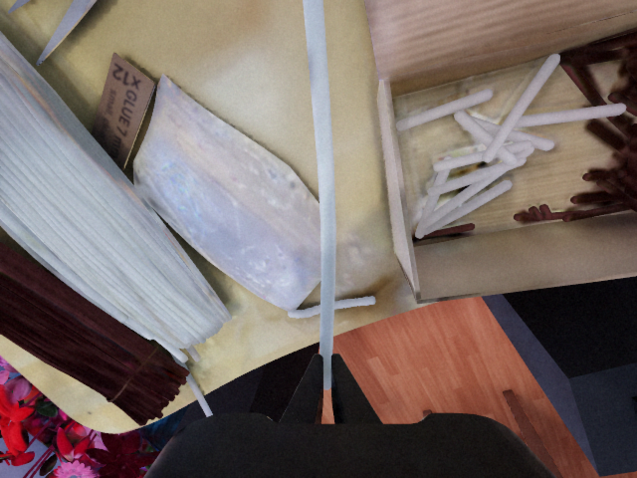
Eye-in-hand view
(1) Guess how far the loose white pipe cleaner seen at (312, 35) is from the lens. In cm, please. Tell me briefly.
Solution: Roughly 9.1 cm.
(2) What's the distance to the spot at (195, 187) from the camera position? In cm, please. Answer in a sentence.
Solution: I'd estimate 21.2 cm.
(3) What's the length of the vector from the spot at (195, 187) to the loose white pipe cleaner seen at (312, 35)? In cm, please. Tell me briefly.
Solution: Close to 14.9 cm.
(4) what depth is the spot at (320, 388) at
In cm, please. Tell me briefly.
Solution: Looks like 11.7 cm.
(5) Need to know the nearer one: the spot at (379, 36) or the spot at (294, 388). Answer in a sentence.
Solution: It looks like the spot at (379, 36) is nearer.
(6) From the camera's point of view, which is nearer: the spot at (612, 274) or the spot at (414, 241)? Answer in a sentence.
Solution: The spot at (612, 274) is nearer the lens.
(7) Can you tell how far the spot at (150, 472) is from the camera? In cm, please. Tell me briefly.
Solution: Maybe 3.1 cm.
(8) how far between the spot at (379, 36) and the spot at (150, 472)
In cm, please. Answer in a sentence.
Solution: They're about 16.6 cm apart.
